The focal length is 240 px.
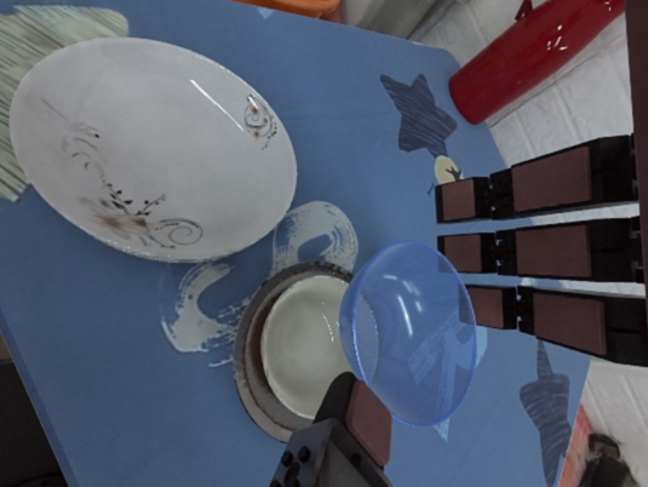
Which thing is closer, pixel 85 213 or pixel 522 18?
pixel 85 213

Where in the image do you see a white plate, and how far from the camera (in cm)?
(121, 155), 17.6 cm

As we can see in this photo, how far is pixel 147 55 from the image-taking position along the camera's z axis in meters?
0.187

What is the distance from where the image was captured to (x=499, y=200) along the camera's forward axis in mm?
146

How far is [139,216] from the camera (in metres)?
0.169

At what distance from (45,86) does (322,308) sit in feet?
0.824

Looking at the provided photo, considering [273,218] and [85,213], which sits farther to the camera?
[273,218]

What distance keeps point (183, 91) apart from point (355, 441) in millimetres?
268

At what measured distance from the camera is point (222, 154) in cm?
21.6

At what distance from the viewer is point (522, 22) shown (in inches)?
17.26

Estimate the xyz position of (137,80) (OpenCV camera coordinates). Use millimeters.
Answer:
(-145, -125, 188)

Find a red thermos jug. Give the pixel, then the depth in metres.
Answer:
(516,57), 0.447 metres

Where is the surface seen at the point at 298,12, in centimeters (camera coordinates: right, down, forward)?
(-5.5, -47.2, 51.0)

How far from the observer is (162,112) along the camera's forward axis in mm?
199

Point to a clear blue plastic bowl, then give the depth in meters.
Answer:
(416, 297), 0.179 meters

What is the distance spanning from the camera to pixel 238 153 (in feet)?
0.735

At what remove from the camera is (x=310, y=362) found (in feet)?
0.731

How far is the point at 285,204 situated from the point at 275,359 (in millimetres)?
133

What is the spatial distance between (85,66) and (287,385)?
273 millimetres

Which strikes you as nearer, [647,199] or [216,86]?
[647,199]
